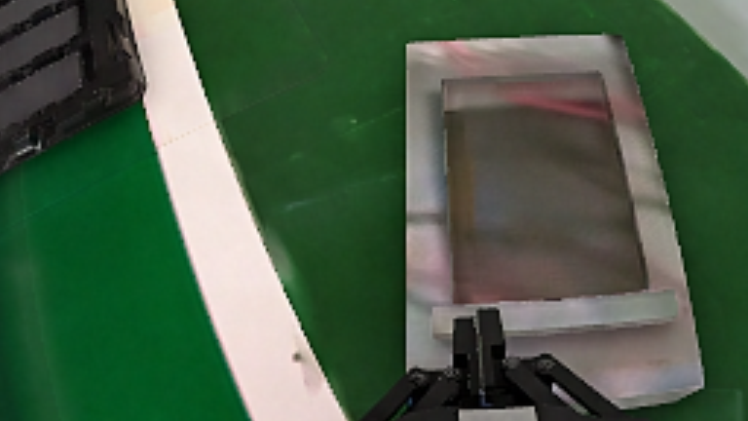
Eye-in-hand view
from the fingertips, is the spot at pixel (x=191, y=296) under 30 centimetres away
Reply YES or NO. YES
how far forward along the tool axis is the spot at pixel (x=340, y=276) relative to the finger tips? 7.1 centimetres
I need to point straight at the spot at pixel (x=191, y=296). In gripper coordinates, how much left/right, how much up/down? 13.7 centimetres to the left, then 4.1 centimetres down
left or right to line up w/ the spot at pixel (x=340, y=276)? Left
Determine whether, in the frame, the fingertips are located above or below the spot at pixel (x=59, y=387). Above
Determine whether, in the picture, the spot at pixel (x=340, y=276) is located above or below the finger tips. Above
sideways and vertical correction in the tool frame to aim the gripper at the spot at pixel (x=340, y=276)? 6.0 centimetres to the left, then 3.0 centimetres down
